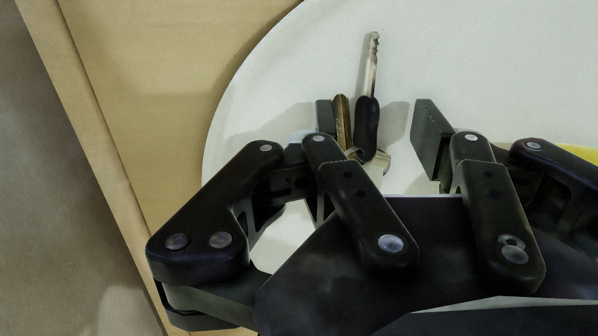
For this image, determine the depth of the spot at (140, 335). -> Around 433 millimeters.
Need to know the nearer one: the spot at (423, 198) or the spot at (466, 123). -> The spot at (423, 198).
distance from camera to the spot at (249, 300)? -> Around 78 millimeters.
Let me know the depth of the spot at (342, 134). -> Around 182 millimeters.
Range to the spot at (62, 171)? -> Around 316 millimeters.
